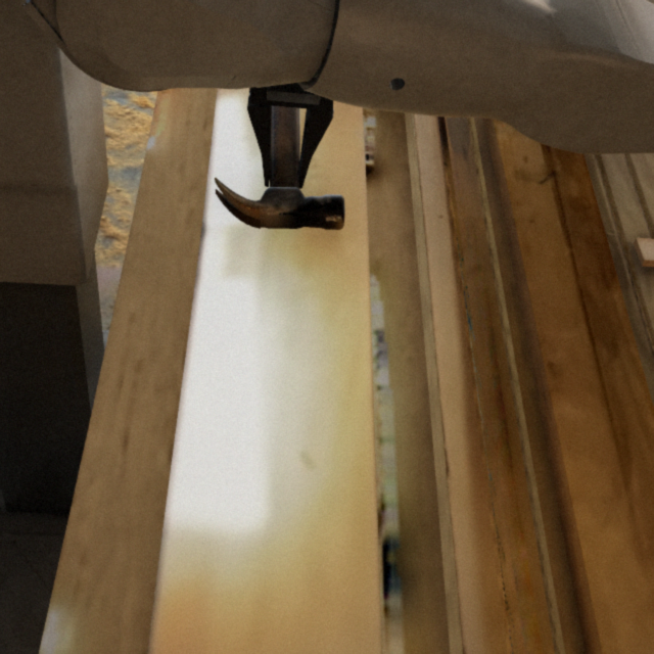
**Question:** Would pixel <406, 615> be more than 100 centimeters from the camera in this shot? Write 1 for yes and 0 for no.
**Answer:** 0

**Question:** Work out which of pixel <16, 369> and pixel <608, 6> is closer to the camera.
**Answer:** pixel <608, 6>

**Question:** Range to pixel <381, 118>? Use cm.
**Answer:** 114.1

